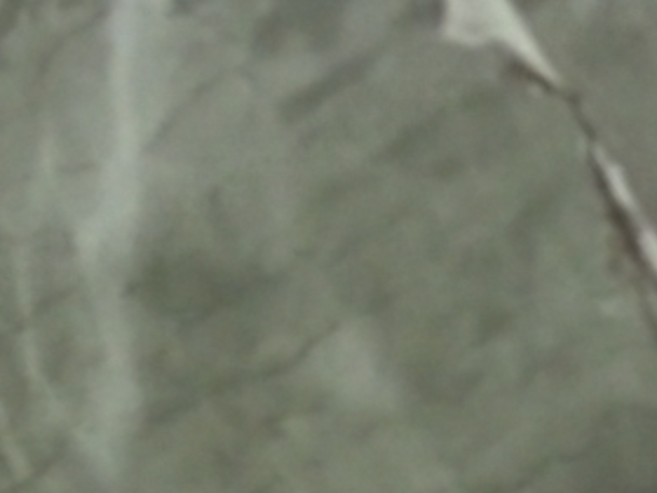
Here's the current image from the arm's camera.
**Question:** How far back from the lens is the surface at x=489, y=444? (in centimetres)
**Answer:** 19.2

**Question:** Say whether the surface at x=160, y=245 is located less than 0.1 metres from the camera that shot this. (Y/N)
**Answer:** N

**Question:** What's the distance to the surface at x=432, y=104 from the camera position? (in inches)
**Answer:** 8.1

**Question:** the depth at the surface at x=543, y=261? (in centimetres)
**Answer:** 19.9

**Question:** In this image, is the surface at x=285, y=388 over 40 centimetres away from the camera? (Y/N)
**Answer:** N

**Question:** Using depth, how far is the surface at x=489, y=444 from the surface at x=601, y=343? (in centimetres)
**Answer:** 1.8

